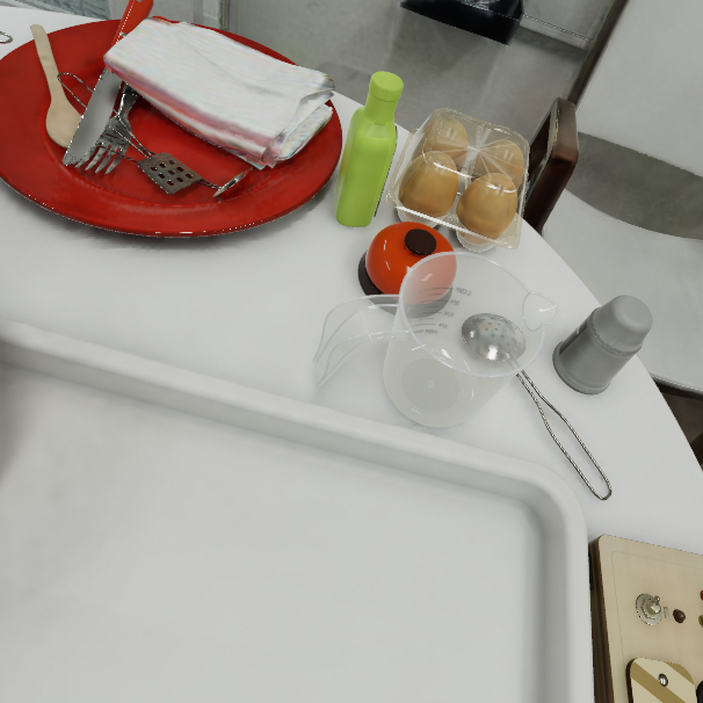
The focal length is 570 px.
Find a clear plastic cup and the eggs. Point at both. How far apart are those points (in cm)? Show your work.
Clear plastic cup: pixel (454, 318), depth: about 37.4 cm
Eggs: pixel (429, 175), depth: about 41.0 cm
Gap in the image plane: about 10.0 cm
Depth gap = 41.0 - 37.4 = 3.6 cm
Straight-line distance = sqrt(gap in the image plane^2 + depth gap^2) = sqrt(10.0^2 + 3.6^2) = 10.6 cm
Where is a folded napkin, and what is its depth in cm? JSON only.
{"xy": [222, 72], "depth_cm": 46.2}
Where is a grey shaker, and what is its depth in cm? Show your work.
Location: (574, 357)
Edge pixels: (565, 383), (644, 304)
Span in the image = sqrt((644 - 565)^2 + (383 - 304)^2) = 112 px
Physical span: about 7.9 cm
Depth = focal length * physical span / span in the image = 570 * 7.9 / 112 = 40.2 cm
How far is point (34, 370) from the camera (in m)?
0.303
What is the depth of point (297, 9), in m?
1.202
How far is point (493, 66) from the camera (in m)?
1.209
